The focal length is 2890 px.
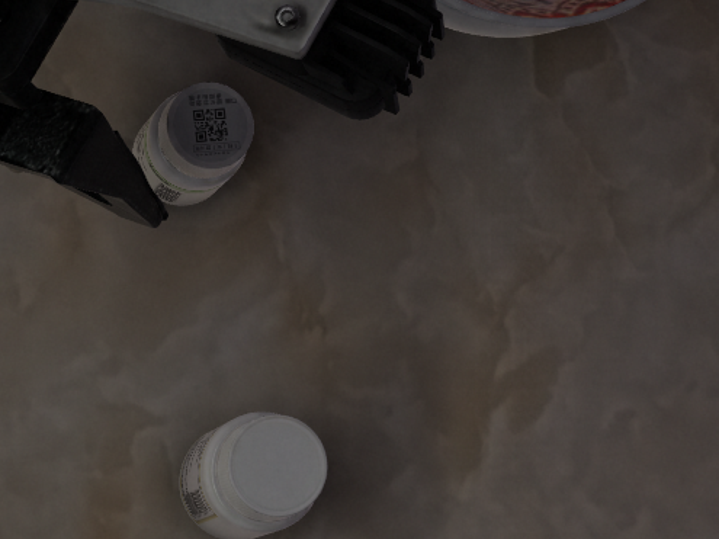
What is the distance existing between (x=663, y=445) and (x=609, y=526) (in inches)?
1.21

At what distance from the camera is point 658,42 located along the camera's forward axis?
35.60 inches

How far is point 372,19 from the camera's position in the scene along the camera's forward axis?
66.2cm

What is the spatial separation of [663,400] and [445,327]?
7.2cm

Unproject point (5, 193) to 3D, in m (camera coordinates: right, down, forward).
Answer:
(-0.104, -0.022, 0.847)

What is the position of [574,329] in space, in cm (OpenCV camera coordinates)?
(6.6, 1.8, 88.3)

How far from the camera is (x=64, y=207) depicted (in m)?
0.85

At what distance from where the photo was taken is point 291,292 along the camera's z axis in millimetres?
863

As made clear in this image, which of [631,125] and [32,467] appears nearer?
[32,467]

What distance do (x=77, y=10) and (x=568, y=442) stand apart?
19.7 cm

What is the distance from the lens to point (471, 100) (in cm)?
88.6

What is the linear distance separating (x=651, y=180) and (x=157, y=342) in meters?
0.16

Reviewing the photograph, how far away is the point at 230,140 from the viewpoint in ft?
2.67

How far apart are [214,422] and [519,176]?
0.12m

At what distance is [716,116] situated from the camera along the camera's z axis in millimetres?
905

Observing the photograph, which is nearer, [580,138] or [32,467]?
[32,467]

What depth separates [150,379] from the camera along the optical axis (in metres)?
0.85

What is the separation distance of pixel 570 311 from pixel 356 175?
7.8 centimetres

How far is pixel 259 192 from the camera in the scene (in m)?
0.87

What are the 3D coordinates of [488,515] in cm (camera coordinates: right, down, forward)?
(3.9, 7.4, 86.7)
